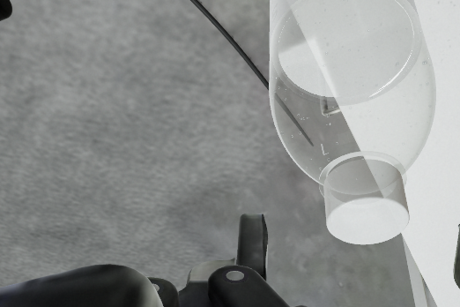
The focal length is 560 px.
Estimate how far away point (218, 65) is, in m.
1.600
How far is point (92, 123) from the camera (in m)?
1.799
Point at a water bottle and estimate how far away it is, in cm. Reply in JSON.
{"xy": [329, 101], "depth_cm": 21.0}
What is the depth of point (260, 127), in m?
1.782
